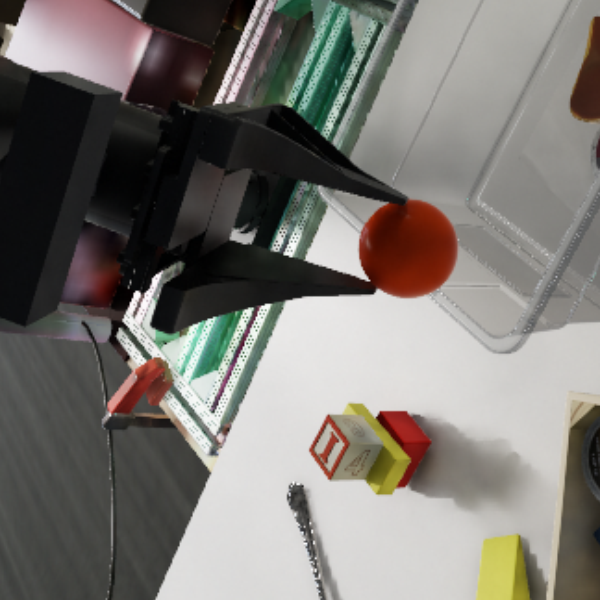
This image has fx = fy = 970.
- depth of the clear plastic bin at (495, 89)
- Its depth is about 63.0cm.
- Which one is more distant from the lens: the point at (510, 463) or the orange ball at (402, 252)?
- The point at (510, 463) sits farther back.
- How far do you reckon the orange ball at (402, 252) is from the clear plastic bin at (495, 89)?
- It's about 22.1cm.
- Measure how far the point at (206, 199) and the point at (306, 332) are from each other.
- Somewhere around 37.1cm.
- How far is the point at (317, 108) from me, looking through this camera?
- Around 98.7cm.
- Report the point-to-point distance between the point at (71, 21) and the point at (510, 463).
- Roughly 94.6cm in a straight line.
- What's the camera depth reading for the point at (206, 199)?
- Roughly 43.0cm from the viewpoint.
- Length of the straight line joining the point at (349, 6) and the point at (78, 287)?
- My estimate is 51.5cm.
